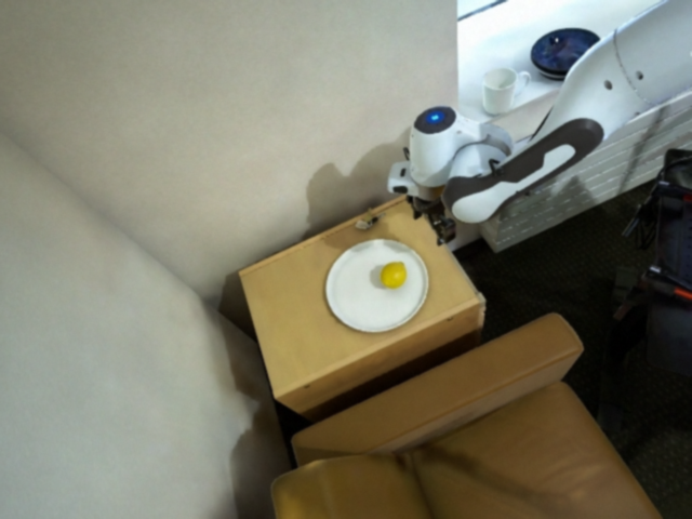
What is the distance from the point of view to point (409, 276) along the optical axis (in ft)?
3.497

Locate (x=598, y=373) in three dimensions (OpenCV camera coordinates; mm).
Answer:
(916, 414, 1507)

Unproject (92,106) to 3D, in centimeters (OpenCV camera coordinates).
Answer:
(-49.4, -29.8, 80.9)

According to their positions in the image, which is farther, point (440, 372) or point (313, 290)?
point (313, 290)

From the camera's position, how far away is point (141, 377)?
2.814ft

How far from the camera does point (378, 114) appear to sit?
3.528 ft

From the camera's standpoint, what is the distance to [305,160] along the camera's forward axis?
110.4 cm

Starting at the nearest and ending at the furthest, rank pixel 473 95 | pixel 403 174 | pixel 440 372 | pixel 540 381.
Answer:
1. pixel 403 174
2. pixel 440 372
3. pixel 540 381
4. pixel 473 95

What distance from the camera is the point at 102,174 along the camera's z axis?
36.40 inches

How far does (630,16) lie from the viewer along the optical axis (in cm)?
130.7

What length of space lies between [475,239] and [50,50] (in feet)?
4.969

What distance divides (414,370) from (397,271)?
370 mm

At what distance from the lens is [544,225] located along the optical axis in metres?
1.629

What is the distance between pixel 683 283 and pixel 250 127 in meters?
1.004

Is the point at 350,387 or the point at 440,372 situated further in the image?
the point at 350,387

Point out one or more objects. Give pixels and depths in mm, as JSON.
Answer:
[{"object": "white cup", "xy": [503, 95], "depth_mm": 1155}, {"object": "yellow lemon", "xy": [391, 276], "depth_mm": 1009}, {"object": "white plate", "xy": [377, 305], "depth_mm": 1044}]

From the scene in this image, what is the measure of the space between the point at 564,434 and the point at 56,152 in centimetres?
133.8

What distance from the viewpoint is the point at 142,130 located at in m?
0.881
